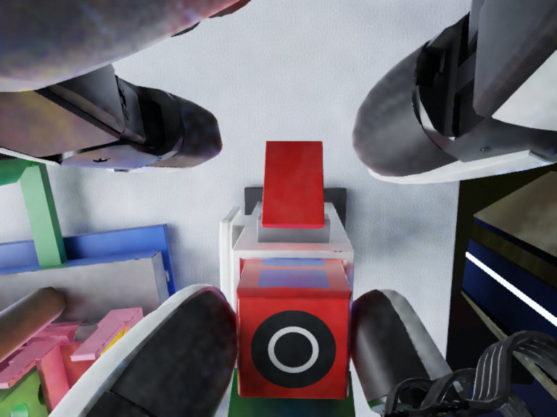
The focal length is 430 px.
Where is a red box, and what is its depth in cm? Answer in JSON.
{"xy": [287, 330], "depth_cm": 11.0}
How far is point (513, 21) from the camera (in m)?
0.06
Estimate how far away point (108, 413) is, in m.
0.09
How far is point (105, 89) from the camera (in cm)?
6.8
